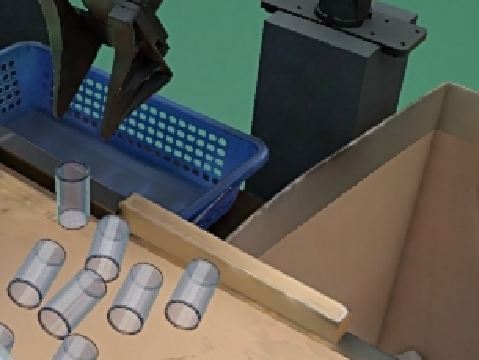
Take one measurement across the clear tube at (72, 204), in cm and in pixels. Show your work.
Actual size ≈ 6.1 cm
Endpoints: (72, 160), (72, 229)
Size in pixels = 229 − 160 = 69 px
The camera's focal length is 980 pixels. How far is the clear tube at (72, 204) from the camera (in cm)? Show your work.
Distance = focal length × actual size ÷ size in pixels = 980 × 6.1 ÷ 69 = 86.6 cm
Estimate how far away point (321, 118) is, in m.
1.219
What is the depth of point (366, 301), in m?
1.370
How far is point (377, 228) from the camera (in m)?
1.278
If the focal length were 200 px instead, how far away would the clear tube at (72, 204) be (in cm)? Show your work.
Distance = focal length × actual size ÷ size in pixels = 200 × 6.1 ÷ 69 = 17.7 cm
